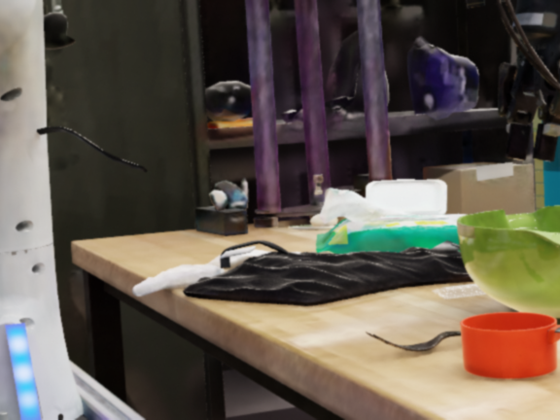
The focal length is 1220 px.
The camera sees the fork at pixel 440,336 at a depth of 1.03 m.
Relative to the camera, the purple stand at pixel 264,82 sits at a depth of 2.02 m.
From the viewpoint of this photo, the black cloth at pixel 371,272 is 1.36 m away.
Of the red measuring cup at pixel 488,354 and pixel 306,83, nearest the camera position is the red measuring cup at pixel 488,354.
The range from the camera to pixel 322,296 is 1.28 m.
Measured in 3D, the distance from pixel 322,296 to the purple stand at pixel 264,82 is 0.80 m.
